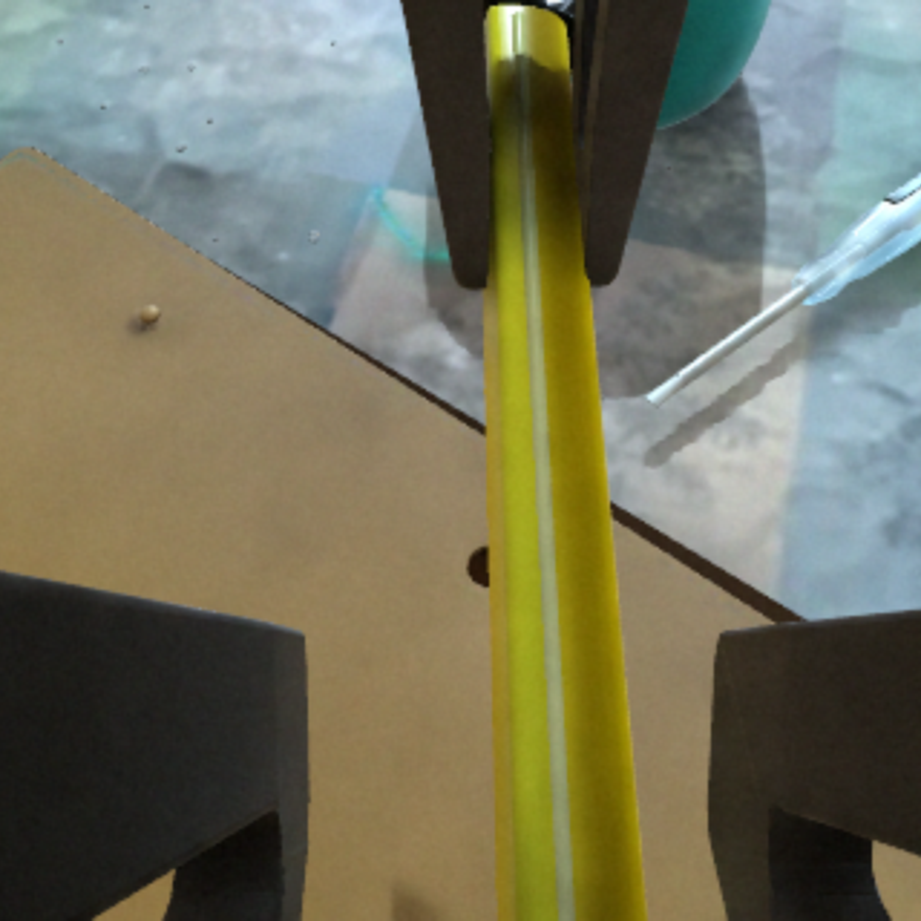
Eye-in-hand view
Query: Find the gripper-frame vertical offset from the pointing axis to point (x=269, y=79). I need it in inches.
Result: up by 2.4 inches
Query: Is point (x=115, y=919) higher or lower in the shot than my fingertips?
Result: lower
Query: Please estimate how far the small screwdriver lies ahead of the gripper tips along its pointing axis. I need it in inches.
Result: 7.7 inches
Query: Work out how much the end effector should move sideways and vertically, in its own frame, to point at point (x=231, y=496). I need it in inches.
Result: left by 1.6 inches / down by 0.7 inches
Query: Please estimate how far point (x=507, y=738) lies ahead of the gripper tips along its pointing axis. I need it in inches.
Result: 0.8 inches
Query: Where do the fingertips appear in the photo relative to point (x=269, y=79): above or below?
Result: below
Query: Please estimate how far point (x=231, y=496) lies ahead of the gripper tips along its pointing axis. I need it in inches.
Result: 5.4 inches
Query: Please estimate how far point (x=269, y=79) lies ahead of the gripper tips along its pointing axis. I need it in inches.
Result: 10.1 inches
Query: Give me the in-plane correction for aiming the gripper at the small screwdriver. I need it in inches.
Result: right by 3.5 inches / up by 1.0 inches
